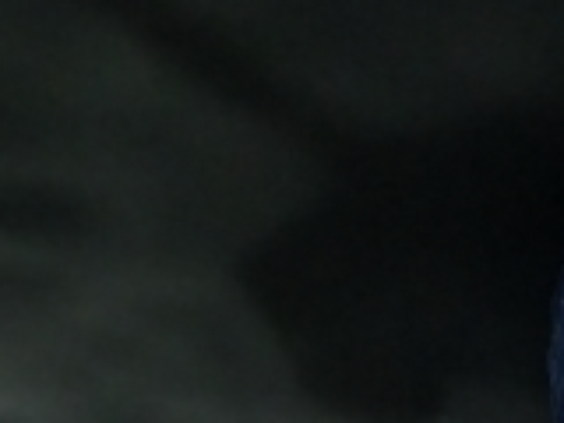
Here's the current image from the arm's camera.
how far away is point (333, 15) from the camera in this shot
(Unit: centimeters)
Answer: 11.8 centimeters.
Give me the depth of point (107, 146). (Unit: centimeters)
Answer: 13.5 centimeters.
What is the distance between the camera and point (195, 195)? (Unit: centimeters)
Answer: 13.9 centimeters.
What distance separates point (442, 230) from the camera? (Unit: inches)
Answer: 5.5 inches.
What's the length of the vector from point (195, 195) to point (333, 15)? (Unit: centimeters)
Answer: 2.7 centimeters.
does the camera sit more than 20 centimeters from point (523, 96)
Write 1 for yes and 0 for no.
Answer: 0
